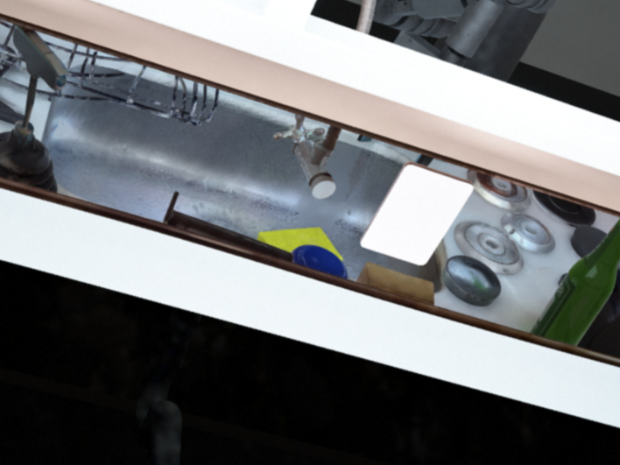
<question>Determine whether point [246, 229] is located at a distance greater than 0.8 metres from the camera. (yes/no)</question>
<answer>yes</answer>
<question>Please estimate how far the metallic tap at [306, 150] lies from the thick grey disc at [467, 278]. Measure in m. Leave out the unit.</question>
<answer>0.38</answer>
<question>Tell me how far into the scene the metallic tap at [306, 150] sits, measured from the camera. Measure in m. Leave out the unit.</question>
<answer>1.30</answer>
